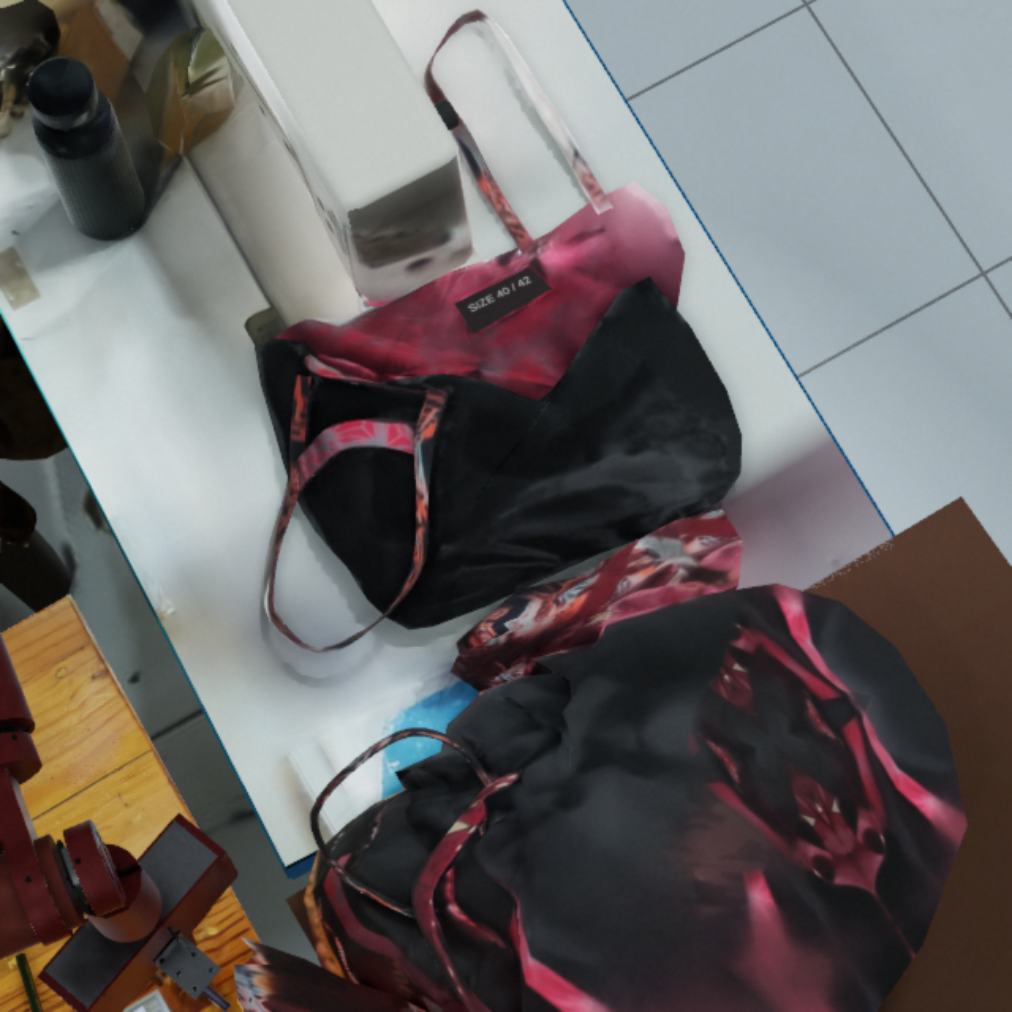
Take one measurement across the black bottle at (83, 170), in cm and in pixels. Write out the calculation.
Actual size: about 6.8 cm
Endpoints: (53, 183), (129, 153)
Size in the image = sqrt((129 - 53)^2 + (183 - 153)^2) = 82 px
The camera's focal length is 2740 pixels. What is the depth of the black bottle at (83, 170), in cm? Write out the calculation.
Depth = focal length * actual size / size in the image = 2740 * 6.8 / 82 = 227.2 cm
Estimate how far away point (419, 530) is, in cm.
219.0
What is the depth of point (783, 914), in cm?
198.8
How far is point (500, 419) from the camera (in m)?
2.25
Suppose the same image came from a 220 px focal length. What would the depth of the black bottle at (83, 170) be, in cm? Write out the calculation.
Depth = focal length * actual size / size in the image = 220 * 6.8 / 82 = 18.2 cm
